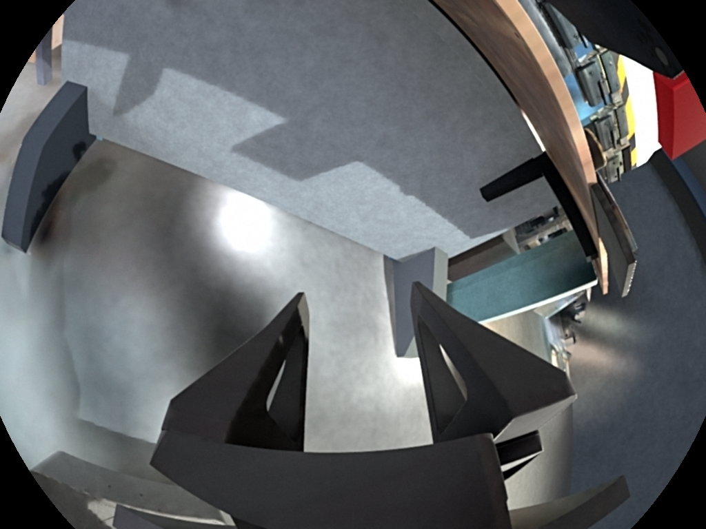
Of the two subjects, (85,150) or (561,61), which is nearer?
(561,61)

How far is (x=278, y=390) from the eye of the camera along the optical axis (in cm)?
9.3

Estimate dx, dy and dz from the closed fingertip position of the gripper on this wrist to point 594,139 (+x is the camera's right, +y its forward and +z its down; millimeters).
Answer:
(334, 112, -189)

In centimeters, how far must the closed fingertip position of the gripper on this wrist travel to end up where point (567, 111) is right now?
29.6

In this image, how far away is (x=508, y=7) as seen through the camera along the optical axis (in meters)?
0.111

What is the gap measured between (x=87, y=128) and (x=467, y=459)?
1.167 meters

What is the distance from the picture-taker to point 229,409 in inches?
1.78

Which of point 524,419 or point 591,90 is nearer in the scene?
point 524,419

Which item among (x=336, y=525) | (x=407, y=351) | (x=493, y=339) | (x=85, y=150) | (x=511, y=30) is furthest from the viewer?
(x=407, y=351)

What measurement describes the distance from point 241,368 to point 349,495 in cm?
4.1

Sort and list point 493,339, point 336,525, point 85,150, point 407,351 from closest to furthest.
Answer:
point 336,525
point 493,339
point 85,150
point 407,351

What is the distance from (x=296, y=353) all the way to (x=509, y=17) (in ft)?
0.917

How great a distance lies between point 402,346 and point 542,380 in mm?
1183

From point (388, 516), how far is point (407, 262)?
1.303m

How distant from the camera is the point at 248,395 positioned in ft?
0.168

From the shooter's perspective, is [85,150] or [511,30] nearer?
[511,30]

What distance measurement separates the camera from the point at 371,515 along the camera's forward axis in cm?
2.9

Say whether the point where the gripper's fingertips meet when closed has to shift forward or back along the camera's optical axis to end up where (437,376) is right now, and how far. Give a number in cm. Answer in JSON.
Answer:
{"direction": "back", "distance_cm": 2.5}

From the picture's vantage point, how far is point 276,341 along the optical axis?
73mm

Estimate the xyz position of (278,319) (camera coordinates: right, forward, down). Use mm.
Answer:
(-26, 87, 19)

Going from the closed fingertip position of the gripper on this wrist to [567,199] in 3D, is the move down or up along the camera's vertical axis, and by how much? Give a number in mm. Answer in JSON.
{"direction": "up", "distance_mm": 199}

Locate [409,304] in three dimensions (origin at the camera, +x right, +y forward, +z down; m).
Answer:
(0.262, 1.208, 0.188)

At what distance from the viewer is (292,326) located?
0.090 metres

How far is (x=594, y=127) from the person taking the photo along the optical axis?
53.3 centimetres

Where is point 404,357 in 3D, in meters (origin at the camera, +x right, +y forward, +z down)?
(0.240, 1.172, 0.437)

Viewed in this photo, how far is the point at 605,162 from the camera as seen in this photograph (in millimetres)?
235

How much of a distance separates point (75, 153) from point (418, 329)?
3.711 ft
